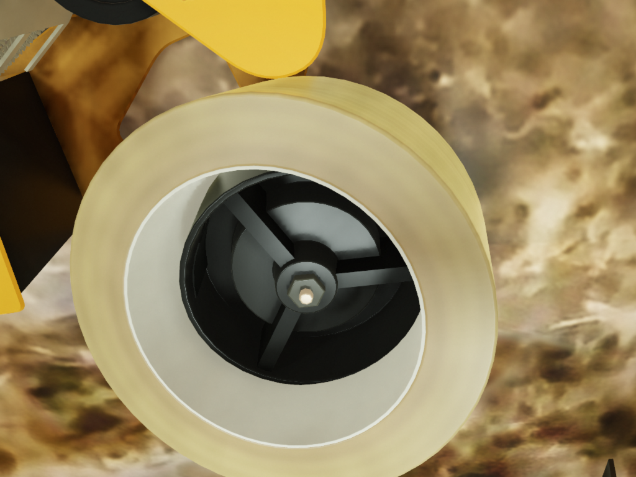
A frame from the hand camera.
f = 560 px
Compared with the spot at x=5, y=23, the spot at x=46, y=152 is farther from the lens by 5 cm.
Measured from the camera, the pale yellow tape roll seen at x=405, y=159 is 12 cm away.
The estimated depth of the spot at x=247, y=30 from the camera is 12 cm.
The picture puts the spot at x=387, y=100 at a depth of 15 cm.
The estimated depth of the spot at x=297, y=192 from the camera is 16 cm.
From where the picture was taken, the spot at x=312, y=358 is about 19 cm away.
Between the pale yellow tape roll seen at x=405, y=159 and the spot at x=387, y=100, the distance is 4 cm.
